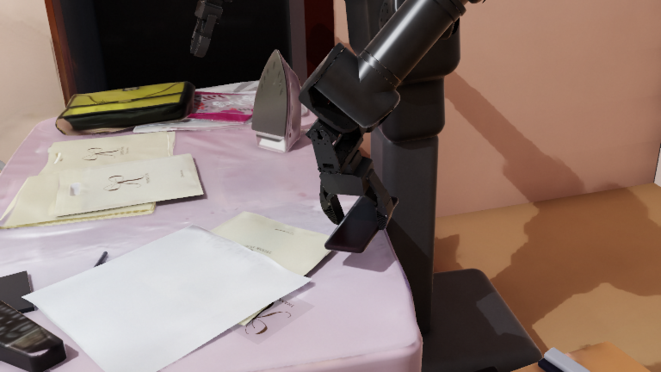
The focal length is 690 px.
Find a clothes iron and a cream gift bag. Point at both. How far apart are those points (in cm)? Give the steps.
Clothes iron: at (280, 131), depth: about 173.1 cm
Cream gift bag: at (89, 195), depth: about 151.9 cm
Difference in the image plane: about 43.8 cm
Depth difference = 173.1 - 151.9 = 21.2 cm
Straight-line distance = sqrt(difference in the image plane^2 + depth difference^2) = sqrt(43.8^2 + 21.2^2) = 48.7 cm
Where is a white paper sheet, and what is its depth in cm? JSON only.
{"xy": [151, 288], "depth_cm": 118.3}
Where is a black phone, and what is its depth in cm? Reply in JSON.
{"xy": [349, 229], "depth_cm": 123.8}
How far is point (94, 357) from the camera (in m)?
1.025
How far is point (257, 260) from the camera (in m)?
1.248
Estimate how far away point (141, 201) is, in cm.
148.2
